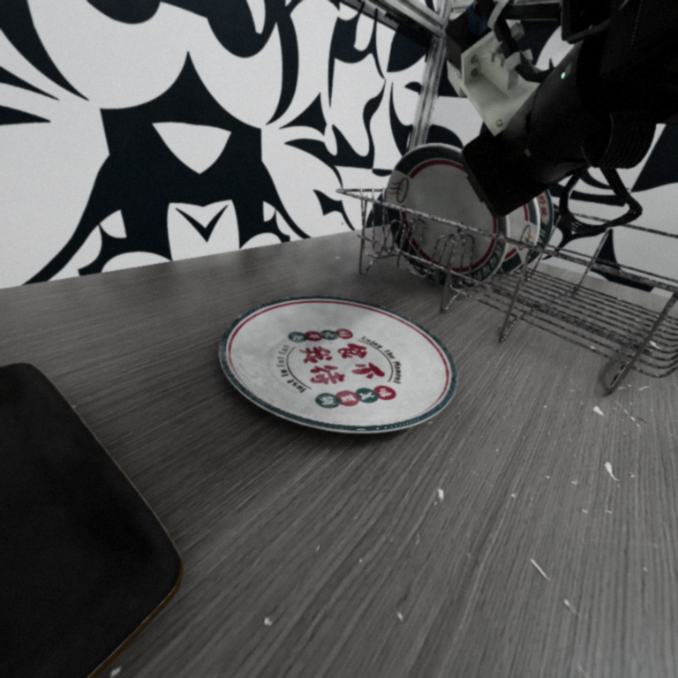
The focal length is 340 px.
Could you estimate how far the metal wire dish rack seen at x=640, y=350 is from the camera (mm)?
roughly 286 mm
Not the pixel distance, the real one: how far is the white plate seen at x=312, y=364 from the surface at x=500, y=367 (mm)?
roughly 193 mm
Checking: how far is the surface at x=98, y=415 from the metal wire dish rack seen at x=640, y=350 (mm)?
roughly 420 mm
Which sits in front relative to the camera, the surface at x=385, y=552 or the white plate seen at x=312, y=364?
the surface at x=385, y=552
